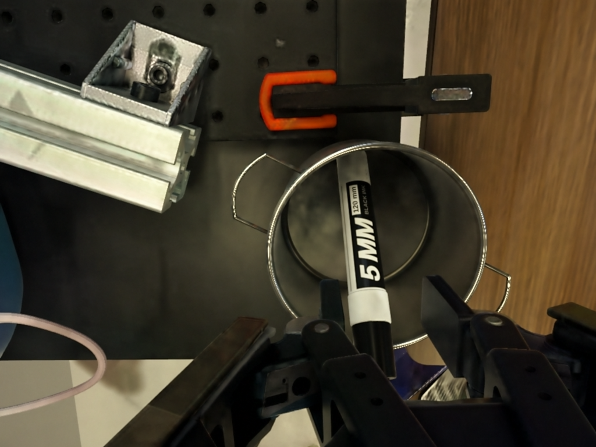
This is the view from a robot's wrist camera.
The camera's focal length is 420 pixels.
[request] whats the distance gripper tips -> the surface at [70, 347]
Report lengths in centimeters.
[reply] 21.2 cm.
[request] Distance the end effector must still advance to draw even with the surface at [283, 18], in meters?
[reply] 0.071 m.
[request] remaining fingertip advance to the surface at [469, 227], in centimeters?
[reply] 2.8 cm.
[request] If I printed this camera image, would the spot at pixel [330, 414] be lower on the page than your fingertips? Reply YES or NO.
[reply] YES.
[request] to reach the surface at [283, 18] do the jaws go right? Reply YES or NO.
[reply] NO.
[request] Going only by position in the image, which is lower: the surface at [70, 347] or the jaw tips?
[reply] The surface at [70, 347].
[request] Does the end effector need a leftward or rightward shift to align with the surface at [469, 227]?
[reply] Right.
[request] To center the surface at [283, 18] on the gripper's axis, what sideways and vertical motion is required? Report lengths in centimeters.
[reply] 4.0 cm left, 11.8 cm up.
